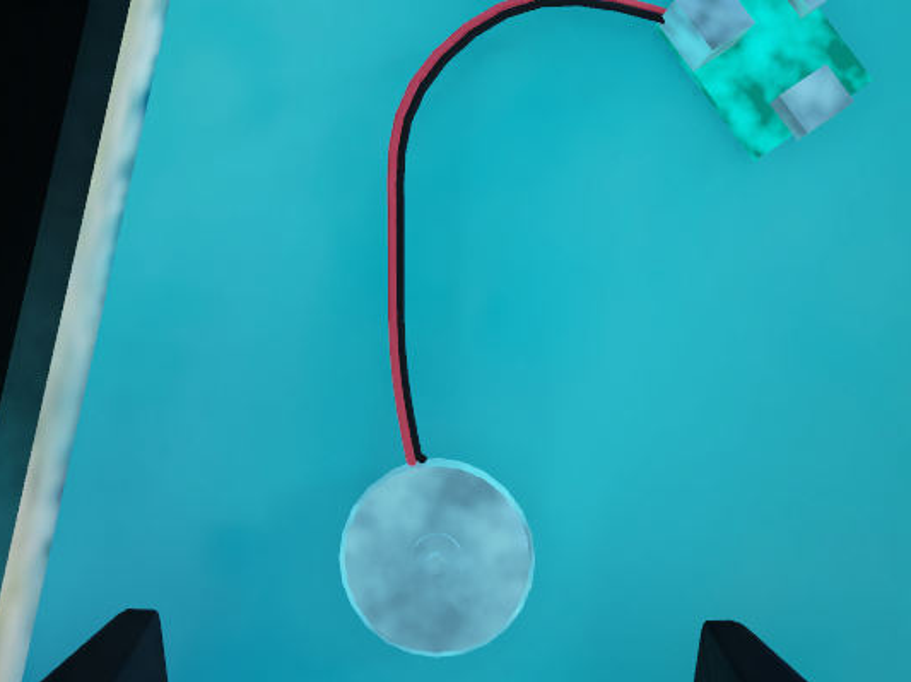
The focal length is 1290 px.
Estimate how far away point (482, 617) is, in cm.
15.7
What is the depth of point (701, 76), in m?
0.168
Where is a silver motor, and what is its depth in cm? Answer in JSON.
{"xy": [424, 527], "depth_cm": 15.8}
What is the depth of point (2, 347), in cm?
87.5
